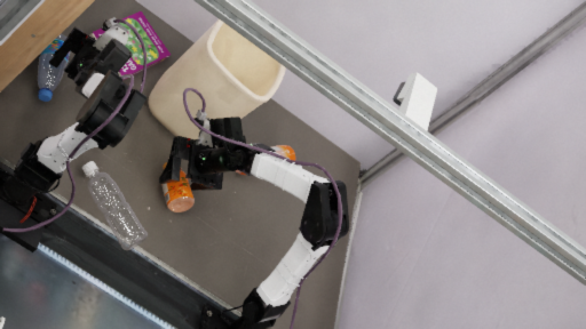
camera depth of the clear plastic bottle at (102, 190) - 3.6 m
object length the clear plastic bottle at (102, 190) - 0.2 m
